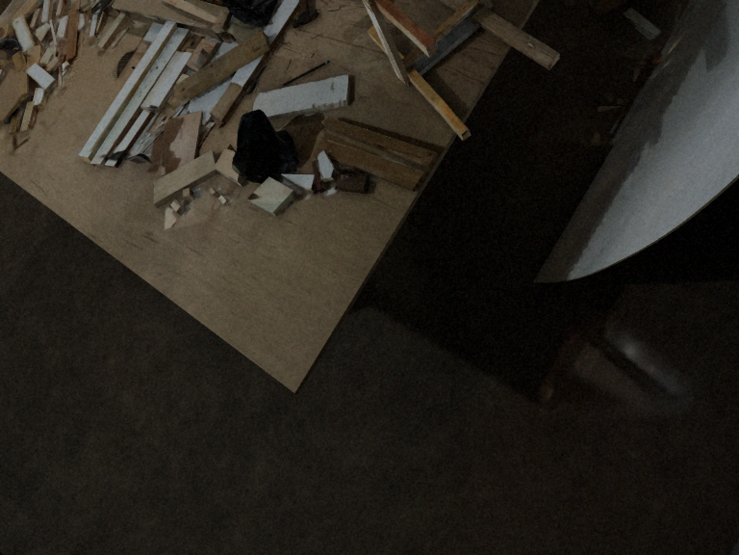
### Let me check the distance from the black bag located at x=252, y=142 to the wide white board located at x=334, y=92. Report lengths in feet.
0.9 ft

### Work out how far point x=342, y=143 is from the camera's viewpoint. Report lengths in feet.
5.4 ft, roughly.

### From the camera, how far is the flat batten located at x=399, y=171, in feet?
The depth is 5.0 ft.

### How much distance lies between the flat batten located at x=399, y=171 and the long white slat located at x=162, y=64, point to point, in feet?
3.5 ft

### please estimate depth for the black bag located at x=252, y=142
Report lengths in feet.
Close to 5.4 ft.

### Based on this photo, what's the distance between point x=610, y=485 and the beige plank located at x=192, y=171, in feet?
Roughly 5.1 ft in a straight line.

